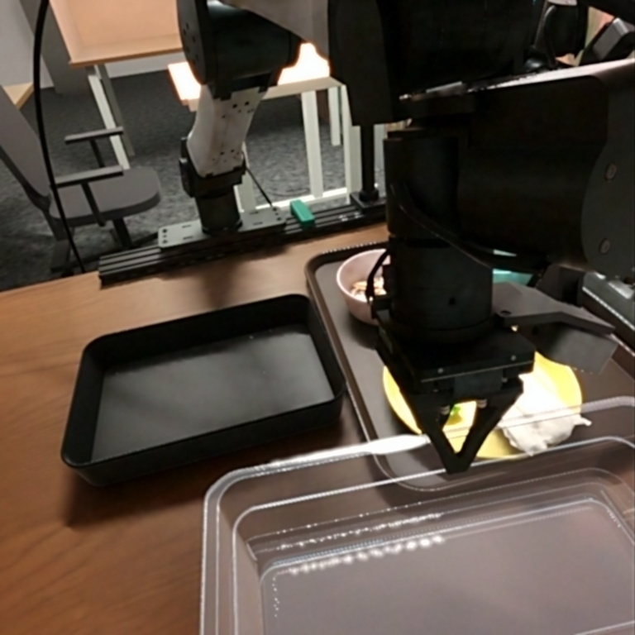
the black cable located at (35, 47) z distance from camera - 565 mm
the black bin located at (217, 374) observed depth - 525 mm
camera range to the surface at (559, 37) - 603 mm
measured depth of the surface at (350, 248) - 689 mm
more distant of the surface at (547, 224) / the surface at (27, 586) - The surface at (27, 586)
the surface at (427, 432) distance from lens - 265 mm
